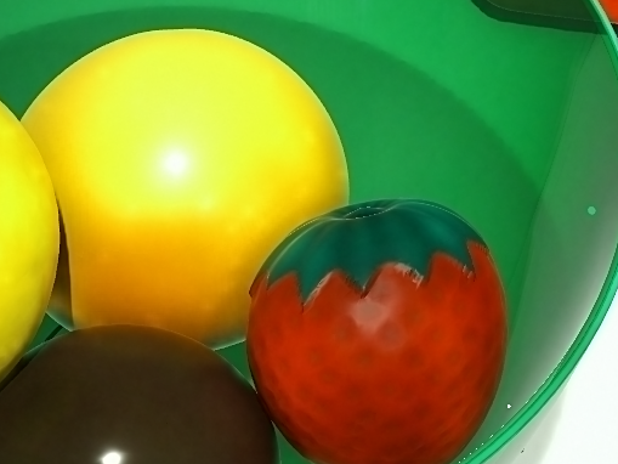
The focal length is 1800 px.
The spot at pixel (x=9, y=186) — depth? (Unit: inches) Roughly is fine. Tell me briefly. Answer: Depth: 11 in.
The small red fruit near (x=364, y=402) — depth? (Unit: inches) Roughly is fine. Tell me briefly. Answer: Depth: 11 in.
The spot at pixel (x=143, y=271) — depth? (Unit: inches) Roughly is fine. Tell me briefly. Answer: Depth: 12 in.
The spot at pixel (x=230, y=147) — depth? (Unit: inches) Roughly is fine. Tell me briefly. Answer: Depth: 12 in.
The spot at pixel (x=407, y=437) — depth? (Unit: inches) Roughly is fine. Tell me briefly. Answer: Depth: 11 in.
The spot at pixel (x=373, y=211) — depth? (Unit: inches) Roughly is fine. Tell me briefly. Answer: Depth: 11 in.
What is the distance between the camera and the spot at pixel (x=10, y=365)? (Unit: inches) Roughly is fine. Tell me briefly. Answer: 11 in or so.
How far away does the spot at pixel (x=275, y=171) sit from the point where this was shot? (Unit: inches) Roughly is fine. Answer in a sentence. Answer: It's about 12 in away.
